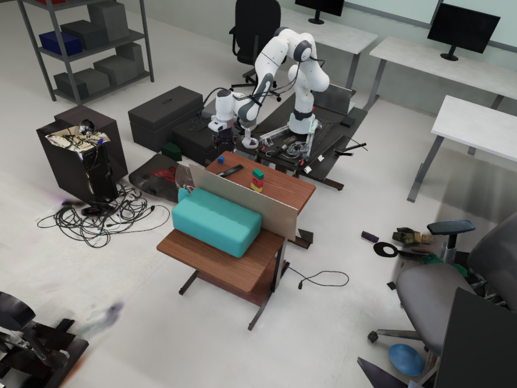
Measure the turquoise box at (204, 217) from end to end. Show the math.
Actual size ~ 42.1 cm
Endpoints: (176, 205), (254, 238)
Size in pixels = sqrt((254 - 176)**2 + (238 - 205)**2) = 85 px
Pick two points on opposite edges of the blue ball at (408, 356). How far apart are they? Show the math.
Actual size ~ 15.9 cm
Endpoints: (396, 369), (415, 349)
Size in pixels = sqrt((415 - 396)**2 + (369 - 349)**2) = 28 px
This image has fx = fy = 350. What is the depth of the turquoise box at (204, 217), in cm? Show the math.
Distance = focal length * actual size / size in pixels = 350 * 42.1 / 85 = 173.4 cm
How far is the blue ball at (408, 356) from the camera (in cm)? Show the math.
Distance = focal length * actual size / size in pixels = 350 * 15.9 / 28 = 198.8 cm
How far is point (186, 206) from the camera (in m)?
1.760
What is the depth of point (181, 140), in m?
3.158
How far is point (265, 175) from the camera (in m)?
2.002
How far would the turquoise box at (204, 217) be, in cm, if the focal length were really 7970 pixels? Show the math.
Distance = focal length * actual size / size in pixels = 7970 * 42.1 / 85 = 3947.5 cm
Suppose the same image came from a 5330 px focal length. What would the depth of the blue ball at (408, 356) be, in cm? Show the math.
Distance = focal length * actual size / size in pixels = 5330 * 15.9 / 28 = 3026.7 cm
